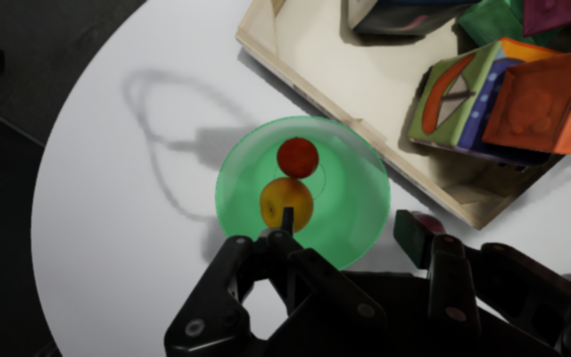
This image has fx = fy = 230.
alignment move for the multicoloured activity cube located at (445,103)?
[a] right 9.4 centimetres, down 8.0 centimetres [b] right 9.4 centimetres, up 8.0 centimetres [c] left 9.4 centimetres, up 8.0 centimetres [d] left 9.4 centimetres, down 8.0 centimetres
b

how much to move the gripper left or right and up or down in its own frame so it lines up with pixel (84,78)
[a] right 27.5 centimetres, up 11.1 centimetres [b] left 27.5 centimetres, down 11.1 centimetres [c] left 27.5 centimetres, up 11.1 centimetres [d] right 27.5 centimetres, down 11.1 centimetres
c

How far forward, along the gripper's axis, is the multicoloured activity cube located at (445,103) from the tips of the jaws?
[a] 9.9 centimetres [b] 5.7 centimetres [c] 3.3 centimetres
b

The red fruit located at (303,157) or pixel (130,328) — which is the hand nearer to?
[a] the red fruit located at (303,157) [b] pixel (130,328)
a

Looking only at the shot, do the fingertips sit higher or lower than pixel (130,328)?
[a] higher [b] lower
a

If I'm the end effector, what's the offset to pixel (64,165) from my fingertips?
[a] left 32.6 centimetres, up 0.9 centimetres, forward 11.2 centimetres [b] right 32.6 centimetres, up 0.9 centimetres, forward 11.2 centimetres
a

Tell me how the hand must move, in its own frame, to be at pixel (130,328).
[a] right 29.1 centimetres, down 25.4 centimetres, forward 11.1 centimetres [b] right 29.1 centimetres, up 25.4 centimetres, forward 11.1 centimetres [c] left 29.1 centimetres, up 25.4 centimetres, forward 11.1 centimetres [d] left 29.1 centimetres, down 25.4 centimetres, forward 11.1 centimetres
d

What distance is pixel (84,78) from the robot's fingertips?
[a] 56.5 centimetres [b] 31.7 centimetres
b

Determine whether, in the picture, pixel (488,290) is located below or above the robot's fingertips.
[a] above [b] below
b

